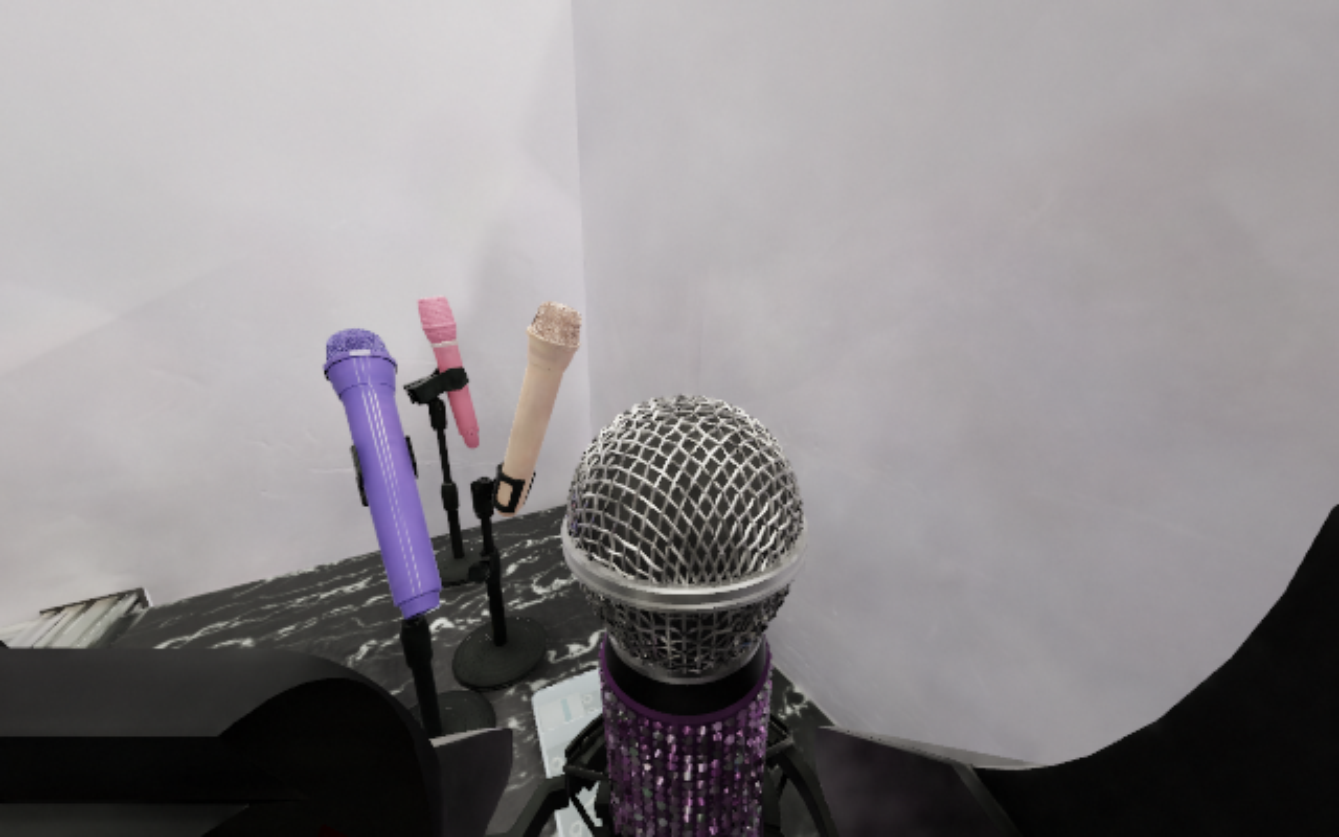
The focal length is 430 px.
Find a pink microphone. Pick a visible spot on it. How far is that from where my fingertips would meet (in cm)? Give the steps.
Where the fingertips would meet: pixel (663, 717), depth ≈ 10.8 cm
Pink microphone: pixel (440, 319), depth ≈ 60.6 cm
Forward = object depth − fingertip depth = 60.6 − 10.8 = 49.8 cm
Right of the fingertips ≈ -32.3 cm
Down from the fingertips ≈ -21.6 cm
Distance = √(forward² + right² + down²) = √(49.8² + (-32.3)² + (-21.6)²) = 63.2 cm
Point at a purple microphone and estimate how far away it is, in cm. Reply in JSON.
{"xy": [409, 553], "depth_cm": 30.1}
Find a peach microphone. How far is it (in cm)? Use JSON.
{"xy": [553, 356], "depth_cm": 39.3}
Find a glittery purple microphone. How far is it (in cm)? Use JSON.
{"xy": [672, 490], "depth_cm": 6.9}
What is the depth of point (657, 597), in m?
0.068
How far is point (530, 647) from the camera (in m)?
0.530
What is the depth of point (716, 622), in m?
0.074
